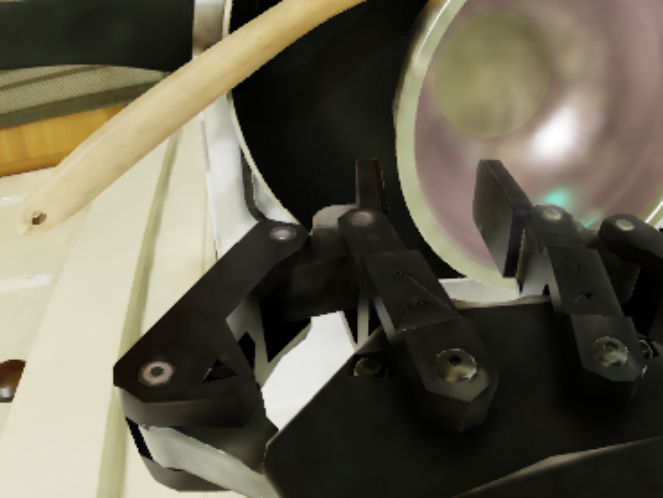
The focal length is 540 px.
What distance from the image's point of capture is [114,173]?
208mm

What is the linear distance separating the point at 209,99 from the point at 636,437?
0.196 m

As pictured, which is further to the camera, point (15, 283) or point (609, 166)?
point (15, 283)

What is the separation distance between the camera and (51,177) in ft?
0.646

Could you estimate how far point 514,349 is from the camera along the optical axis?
8.8 cm

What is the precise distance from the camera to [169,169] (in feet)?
2.572

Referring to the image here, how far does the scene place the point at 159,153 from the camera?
790 millimetres

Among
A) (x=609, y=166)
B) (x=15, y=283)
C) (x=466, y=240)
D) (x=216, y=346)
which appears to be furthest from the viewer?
(x=15, y=283)

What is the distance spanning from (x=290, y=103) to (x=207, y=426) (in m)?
0.219

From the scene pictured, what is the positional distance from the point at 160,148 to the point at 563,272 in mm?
797

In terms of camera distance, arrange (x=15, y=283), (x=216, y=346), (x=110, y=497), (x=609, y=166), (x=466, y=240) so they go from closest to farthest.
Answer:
(x=216, y=346) → (x=466, y=240) → (x=609, y=166) → (x=110, y=497) → (x=15, y=283)

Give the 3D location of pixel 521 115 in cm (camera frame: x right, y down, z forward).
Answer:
(11.6, -8.1, 30.7)

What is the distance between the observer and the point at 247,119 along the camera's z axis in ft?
0.802

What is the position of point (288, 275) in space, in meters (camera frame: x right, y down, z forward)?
(-0.009, 0.006, 0.117)

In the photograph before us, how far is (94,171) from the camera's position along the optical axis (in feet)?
0.664

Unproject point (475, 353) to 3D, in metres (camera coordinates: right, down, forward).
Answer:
(0.022, 0.016, 0.078)

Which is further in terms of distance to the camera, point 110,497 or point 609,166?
point 110,497

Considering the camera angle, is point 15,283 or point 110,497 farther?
point 15,283

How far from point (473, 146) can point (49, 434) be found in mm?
343

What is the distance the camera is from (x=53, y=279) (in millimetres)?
755

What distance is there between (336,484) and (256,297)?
4.5 cm

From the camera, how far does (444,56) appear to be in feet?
0.915

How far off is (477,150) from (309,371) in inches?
6.52
